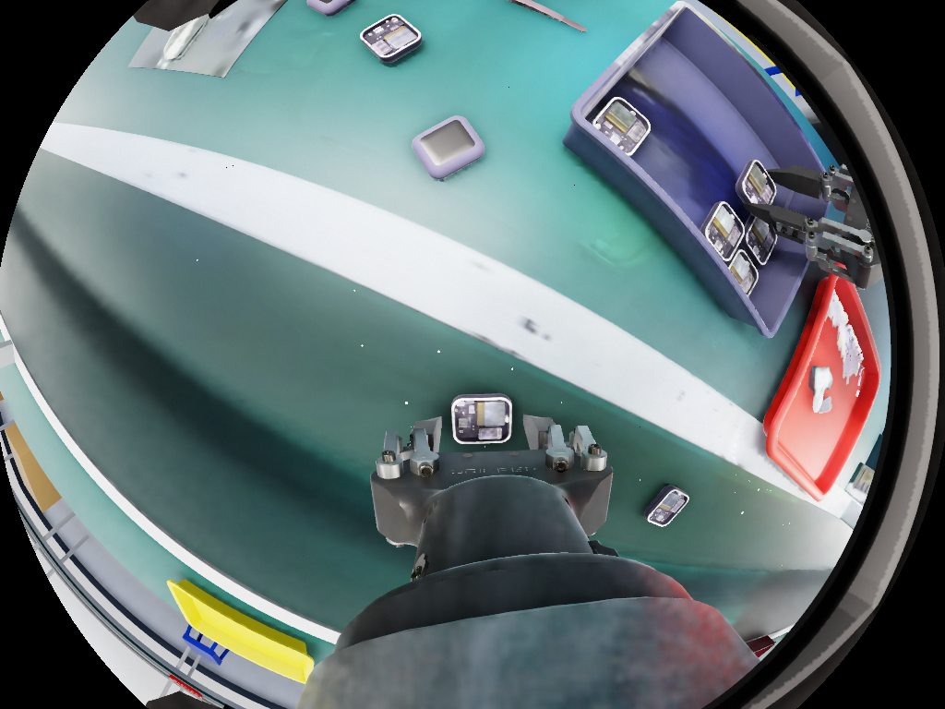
camera view, up or down, to get the fingers pointed at the point at <579, 277>
[1] up
[2] down
Answer: 1
How should the jaws travel relative to themselves to get to the point at <259, 562>?
[1] right by 282 millimeters / up by 230 millimeters / forward by 61 millimeters
[2] left by 282 millimeters / down by 230 millimeters / forward by 61 millimeters
[3] right by 282 millimeters / down by 230 millimeters / forward by 61 millimeters
[4] left by 282 millimeters / up by 230 millimeters / forward by 61 millimeters
Answer: 2
what's the forward distance to the point at <249, 421> from the fingertips along the gripper's pointing direction
[1] 24 millimeters
[2] 36 millimeters
Answer: 1
Relative to the gripper, is the point at <249, 421> on the left?
[1] No
[2] Yes
Answer: 2
Which direction and how far sideways to align the fingertips with the point at <579, 277>?
[1] left by 72 millimeters
[2] right by 72 millimeters
Answer: 2
